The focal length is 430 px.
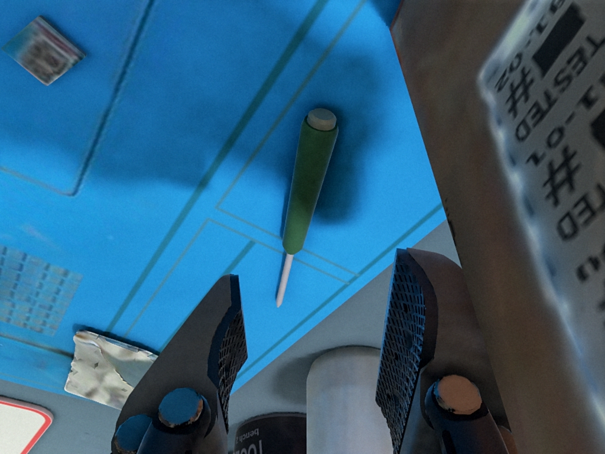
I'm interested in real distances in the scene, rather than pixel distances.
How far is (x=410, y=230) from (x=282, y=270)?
0.197ft

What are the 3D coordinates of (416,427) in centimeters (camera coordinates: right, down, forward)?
(2.2, 3.8, 8.3)

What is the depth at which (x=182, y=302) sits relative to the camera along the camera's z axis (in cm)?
21.8

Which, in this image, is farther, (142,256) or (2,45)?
(142,256)

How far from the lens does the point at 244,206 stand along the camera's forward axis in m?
0.173

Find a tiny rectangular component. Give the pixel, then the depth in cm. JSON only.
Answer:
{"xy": [42, 49], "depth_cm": 12.9}

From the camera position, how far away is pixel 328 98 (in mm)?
141

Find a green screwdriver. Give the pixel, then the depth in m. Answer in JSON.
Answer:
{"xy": [314, 126], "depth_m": 0.136}

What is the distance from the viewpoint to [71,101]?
0.467 ft

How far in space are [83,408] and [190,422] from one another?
288 millimetres

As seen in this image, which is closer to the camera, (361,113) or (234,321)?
(234,321)

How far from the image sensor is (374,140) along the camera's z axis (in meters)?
0.152

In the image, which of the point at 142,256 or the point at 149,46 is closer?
the point at 149,46

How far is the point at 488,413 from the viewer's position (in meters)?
0.073

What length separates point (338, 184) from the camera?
165 millimetres

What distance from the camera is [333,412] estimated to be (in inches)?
8.85

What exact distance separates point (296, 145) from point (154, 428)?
103mm

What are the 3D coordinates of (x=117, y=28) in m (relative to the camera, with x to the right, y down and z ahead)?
(-0.054, -0.058, 0.126)

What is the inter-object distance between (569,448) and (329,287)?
172 millimetres
